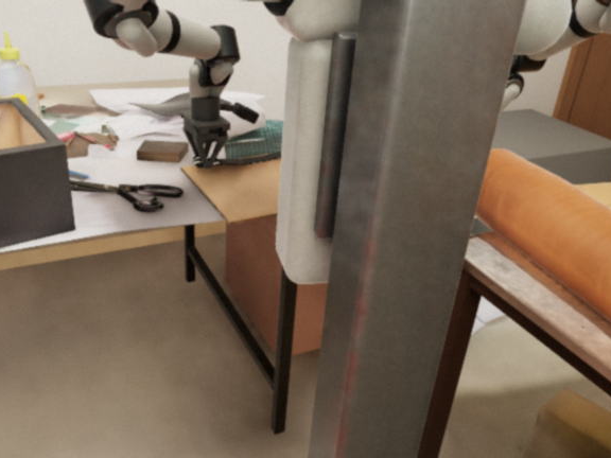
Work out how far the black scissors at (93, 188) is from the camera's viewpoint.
1082 mm, roughly.
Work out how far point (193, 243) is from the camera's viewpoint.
2053 mm, roughly.
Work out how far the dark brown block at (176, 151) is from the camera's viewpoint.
1233 mm, roughly.
